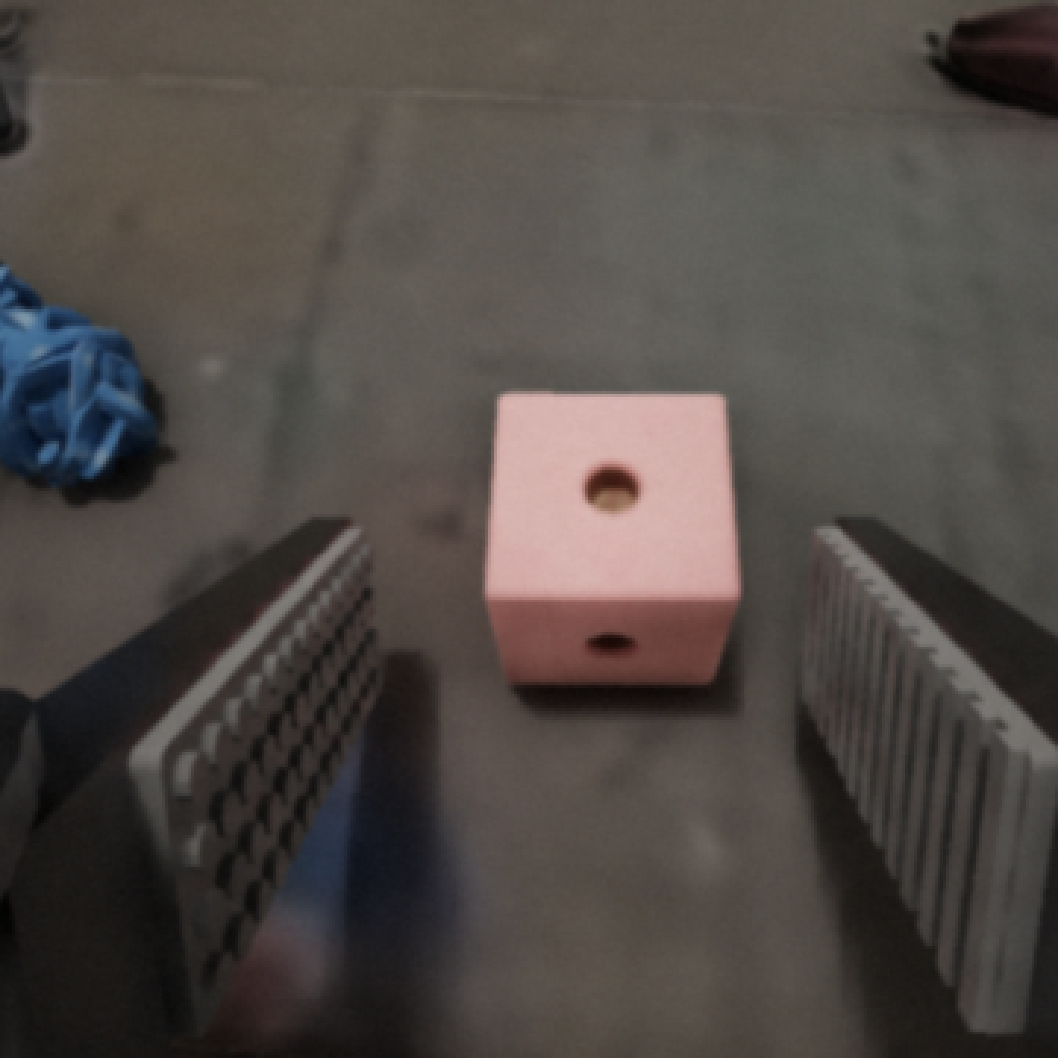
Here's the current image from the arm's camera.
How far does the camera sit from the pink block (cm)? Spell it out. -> eleven centimetres
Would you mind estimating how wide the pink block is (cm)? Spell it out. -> three centimetres
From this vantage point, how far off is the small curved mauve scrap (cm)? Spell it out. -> nineteen centimetres
